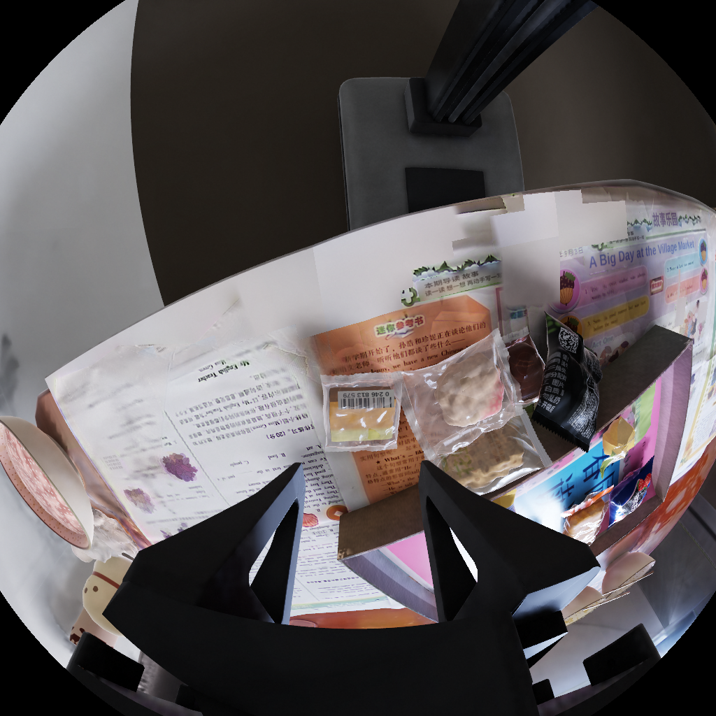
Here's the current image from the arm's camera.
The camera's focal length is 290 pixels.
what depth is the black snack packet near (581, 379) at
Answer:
roughly 4.9in
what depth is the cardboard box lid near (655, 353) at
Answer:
roughly 5.3in
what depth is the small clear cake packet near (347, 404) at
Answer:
roughly 5.5in
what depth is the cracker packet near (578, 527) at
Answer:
roughly 7.2in
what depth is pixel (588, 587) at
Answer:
roughly 11.2in
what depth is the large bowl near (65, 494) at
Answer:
roughly 6.0in
